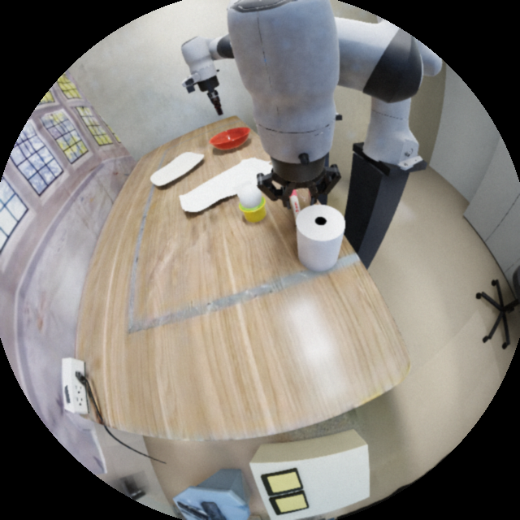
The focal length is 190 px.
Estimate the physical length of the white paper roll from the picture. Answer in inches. ~4.1 in
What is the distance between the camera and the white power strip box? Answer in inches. ~9.6 in
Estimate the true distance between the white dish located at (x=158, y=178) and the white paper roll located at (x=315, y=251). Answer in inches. ~27.3 in
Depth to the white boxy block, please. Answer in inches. ~17.8 in
